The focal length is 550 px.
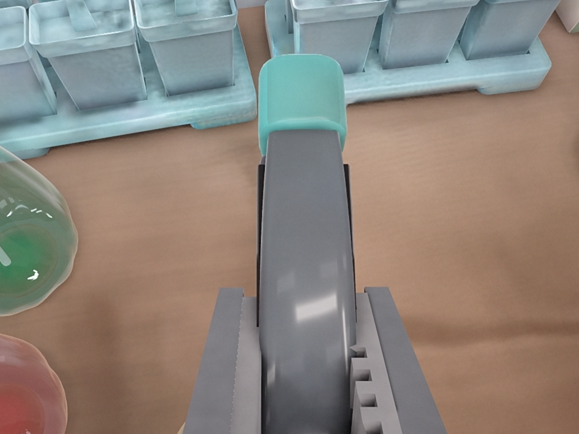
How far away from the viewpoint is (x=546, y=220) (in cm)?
36.9

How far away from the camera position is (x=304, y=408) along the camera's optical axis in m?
0.070

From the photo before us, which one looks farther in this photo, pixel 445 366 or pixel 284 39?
pixel 284 39

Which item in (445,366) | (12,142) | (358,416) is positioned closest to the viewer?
(358,416)

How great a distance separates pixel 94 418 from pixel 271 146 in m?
0.277

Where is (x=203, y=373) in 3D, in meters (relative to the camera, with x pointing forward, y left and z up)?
(0.066, 0.010, -0.019)

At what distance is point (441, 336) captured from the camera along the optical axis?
1.081 feet

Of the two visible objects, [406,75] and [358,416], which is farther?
[406,75]

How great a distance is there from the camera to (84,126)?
370 mm

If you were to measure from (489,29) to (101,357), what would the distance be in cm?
32.9

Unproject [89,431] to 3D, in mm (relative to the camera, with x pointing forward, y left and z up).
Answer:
(300, 109, -118)

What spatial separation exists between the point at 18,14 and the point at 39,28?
0.57 inches

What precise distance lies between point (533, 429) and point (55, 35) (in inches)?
14.07

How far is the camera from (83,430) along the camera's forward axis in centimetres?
30.0

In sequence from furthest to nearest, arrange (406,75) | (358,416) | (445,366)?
(406,75), (445,366), (358,416)

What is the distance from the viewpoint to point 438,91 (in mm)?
405

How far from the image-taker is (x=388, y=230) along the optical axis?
1.190 feet

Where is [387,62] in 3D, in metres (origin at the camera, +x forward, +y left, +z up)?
(0.394, -0.070, 0.110)

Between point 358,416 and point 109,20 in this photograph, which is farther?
point 109,20

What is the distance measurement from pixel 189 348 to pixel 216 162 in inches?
5.18

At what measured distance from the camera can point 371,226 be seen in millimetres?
364

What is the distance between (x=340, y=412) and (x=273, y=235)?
24mm

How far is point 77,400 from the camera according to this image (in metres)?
0.307
